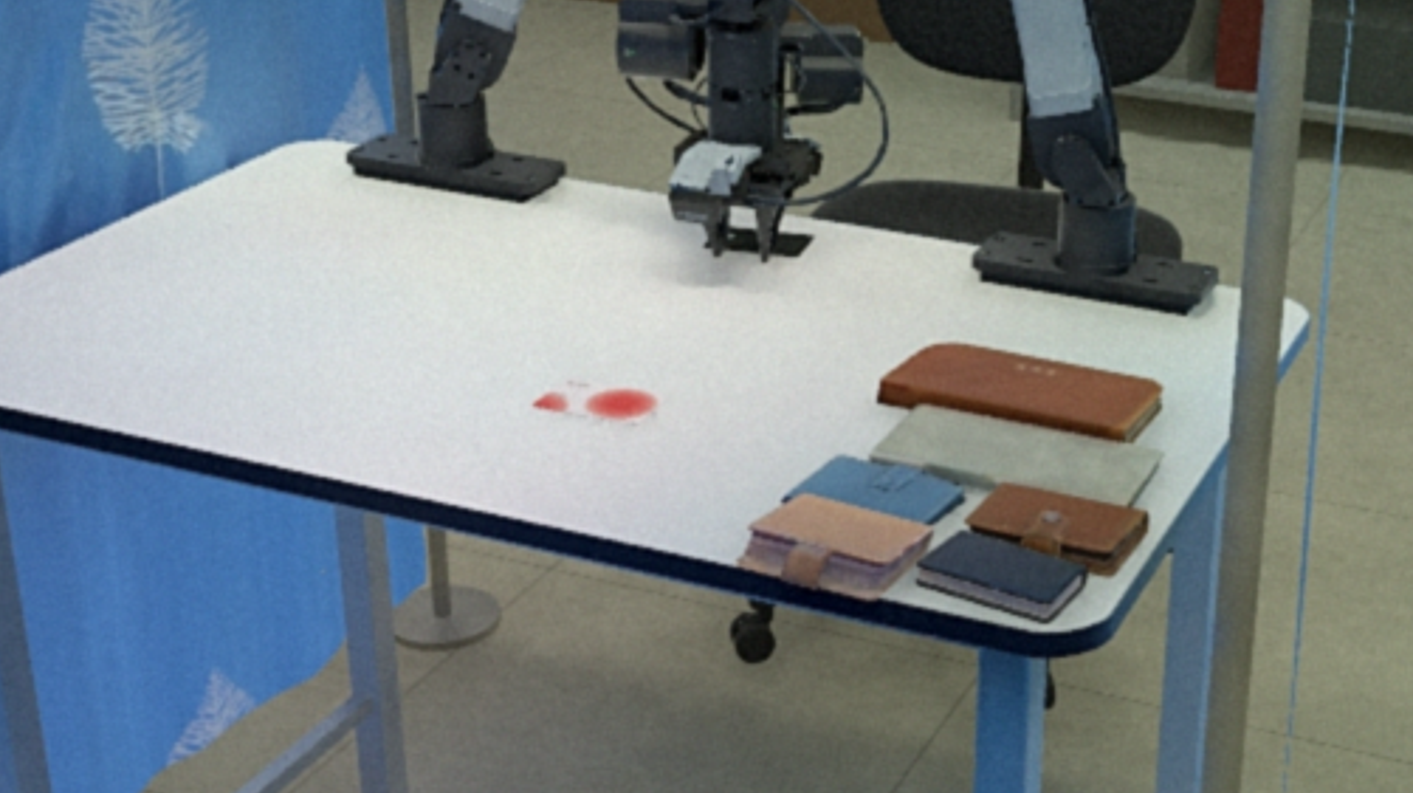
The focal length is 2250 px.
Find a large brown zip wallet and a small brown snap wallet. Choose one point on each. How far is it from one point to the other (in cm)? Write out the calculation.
Large brown zip wallet: at (1039, 404), depth ≈ 162.0 cm
Small brown snap wallet: at (1056, 517), depth ≈ 146.1 cm
Difference in the image plane ≈ 7.0 cm
Depth difference = 162.0 − 146.1 = 15.9 cm
Straight-line distance = √(difference in the image plane² + depth difference²) = √(7.0² + 15.9²) = 17.4 cm
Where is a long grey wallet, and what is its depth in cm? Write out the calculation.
Pixel: (1101, 478)
Opposite edges: (888, 433), (1147, 484)
Size in the image = √((1147 − 888)² + (484 − 433)²) = 264 px
Actual size ≈ 18.9 cm
Distance from the camera = focal length × actual size ÷ size in the image = 2250 × 18.9 ÷ 264 = 161.1 cm
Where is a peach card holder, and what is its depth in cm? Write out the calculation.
Pixel: (810, 529)
Opposite edges: (748, 525), (910, 567)
Size in the image = √((910 − 748)² + (567 − 525)²) = 167 px
Actual size ≈ 10.6 cm
Distance from the camera = focal length × actual size ÷ size in the image = 2250 × 10.6 ÷ 167 = 142.8 cm
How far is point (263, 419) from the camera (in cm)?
160.8
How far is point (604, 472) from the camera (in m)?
1.547
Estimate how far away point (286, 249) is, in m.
1.909
